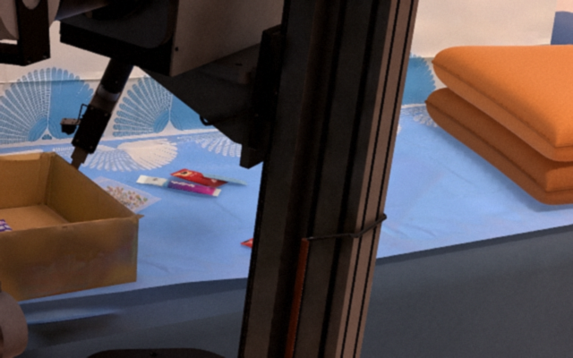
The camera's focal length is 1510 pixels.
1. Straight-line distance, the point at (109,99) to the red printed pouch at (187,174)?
roughly 1.1 feet
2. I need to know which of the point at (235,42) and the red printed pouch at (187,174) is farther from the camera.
the red printed pouch at (187,174)
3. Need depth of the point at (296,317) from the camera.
roughly 6.1 feet
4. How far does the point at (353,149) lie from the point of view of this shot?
roughly 6.0 feet
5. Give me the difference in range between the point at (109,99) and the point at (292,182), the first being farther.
roughly 2.8 feet
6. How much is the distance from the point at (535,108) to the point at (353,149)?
roughly 4.3 feet
